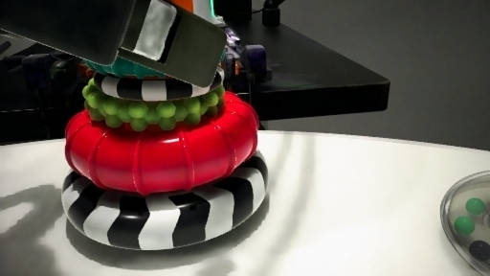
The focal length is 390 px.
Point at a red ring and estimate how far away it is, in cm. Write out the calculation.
Position in the image: (88, 141)
Endpoints: (66, 159), (257, 134)
Size in pixels = sqrt((257 - 66)^2 + (159 - 134)^2) = 193 px
Actual size: about 8.7 cm
Depth = focal length * actual size / size in pixels = 390 * 8.7 / 193 = 17.6 cm
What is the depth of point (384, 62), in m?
1.456
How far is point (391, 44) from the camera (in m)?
1.416
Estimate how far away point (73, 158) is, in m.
0.171
